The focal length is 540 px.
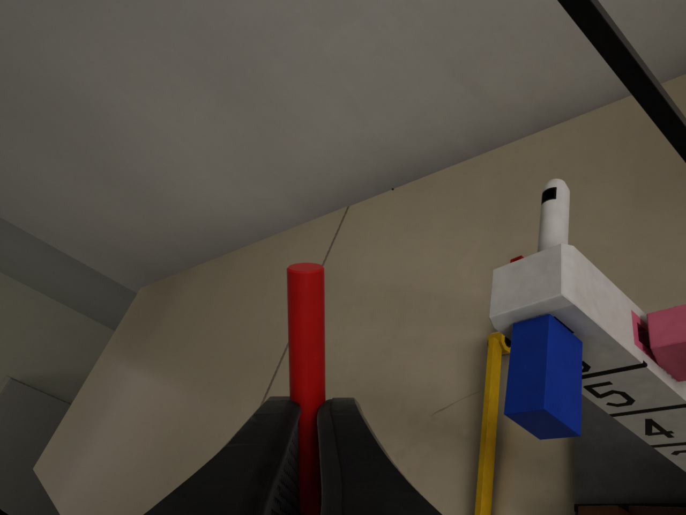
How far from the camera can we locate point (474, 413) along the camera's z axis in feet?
1.577

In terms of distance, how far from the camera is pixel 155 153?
3.495 ft

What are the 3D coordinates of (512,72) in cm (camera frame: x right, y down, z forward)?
(18.3, -19.9, 58.3)

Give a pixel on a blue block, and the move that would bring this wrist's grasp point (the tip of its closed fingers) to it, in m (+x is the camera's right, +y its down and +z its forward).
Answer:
(537,391), offset (0.054, -0.003, 0.032)

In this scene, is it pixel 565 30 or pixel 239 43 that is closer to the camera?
pixel 565 30

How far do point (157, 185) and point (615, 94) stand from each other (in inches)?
37.02

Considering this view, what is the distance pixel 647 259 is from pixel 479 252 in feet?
0.630

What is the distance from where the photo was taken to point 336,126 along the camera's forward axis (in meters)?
0.778

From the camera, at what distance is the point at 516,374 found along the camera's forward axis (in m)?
0.143

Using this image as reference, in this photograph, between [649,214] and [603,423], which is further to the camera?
[649,214]

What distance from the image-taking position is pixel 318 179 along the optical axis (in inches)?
36.26

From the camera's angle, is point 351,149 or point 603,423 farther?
point 351,149

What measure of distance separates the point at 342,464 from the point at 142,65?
2.875ft

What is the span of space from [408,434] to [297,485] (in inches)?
18.17

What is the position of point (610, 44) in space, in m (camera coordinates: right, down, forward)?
(0.097, -0.077, 0.196)

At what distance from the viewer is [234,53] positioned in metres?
0.725

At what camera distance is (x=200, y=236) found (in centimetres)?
136.6

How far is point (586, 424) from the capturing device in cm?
38.3
